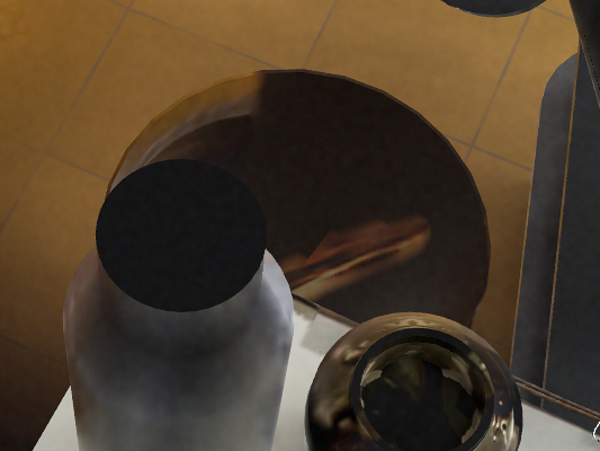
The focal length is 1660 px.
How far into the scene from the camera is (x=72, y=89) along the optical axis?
1719mm

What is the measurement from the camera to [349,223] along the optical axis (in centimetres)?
147.4

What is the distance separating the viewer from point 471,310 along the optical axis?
127.0 cm

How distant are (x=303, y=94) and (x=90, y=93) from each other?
1.367 ft

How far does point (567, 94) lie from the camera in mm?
1491

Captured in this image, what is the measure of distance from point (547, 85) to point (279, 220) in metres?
0.272

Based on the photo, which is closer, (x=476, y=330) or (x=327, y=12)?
(x=476, y=330)

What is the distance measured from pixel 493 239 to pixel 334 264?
0.226 m

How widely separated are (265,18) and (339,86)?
0.444 meters

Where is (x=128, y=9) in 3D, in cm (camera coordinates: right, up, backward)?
(-18.3, 23.0, -176.9)

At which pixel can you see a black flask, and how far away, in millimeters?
(198, 283), 565 millimeters

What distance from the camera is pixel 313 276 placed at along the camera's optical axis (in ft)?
5.108

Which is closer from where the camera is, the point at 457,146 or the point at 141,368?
the point at 141,368

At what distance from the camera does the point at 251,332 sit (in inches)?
23.89

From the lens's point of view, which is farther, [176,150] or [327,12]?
[327,12]

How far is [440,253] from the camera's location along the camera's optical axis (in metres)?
1.369

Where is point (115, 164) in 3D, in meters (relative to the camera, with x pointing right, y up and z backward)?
(-0.188, 0.062, -1.684)

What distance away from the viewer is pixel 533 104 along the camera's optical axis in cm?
175.4
